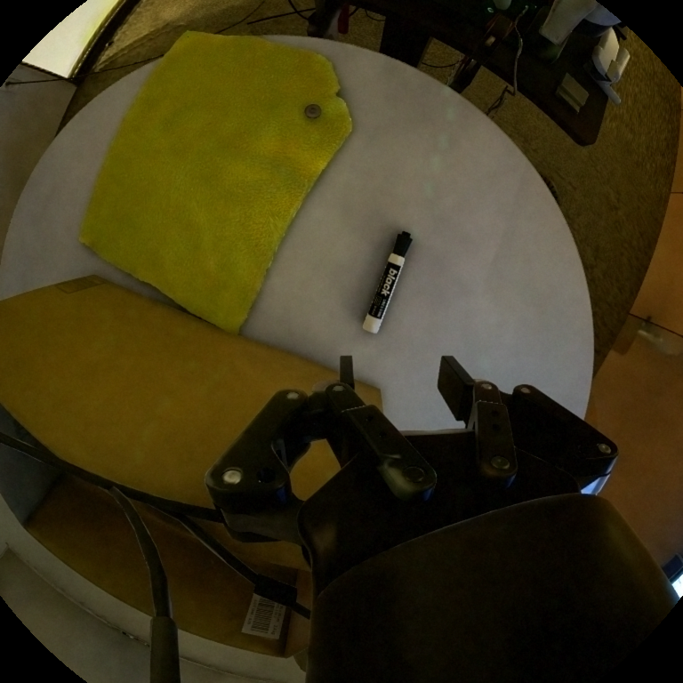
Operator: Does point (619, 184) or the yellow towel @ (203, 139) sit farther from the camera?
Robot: point (619, 184)
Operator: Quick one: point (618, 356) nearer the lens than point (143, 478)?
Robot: no
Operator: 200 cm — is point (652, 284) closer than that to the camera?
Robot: yes
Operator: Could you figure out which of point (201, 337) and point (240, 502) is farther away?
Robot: point (201, 337)
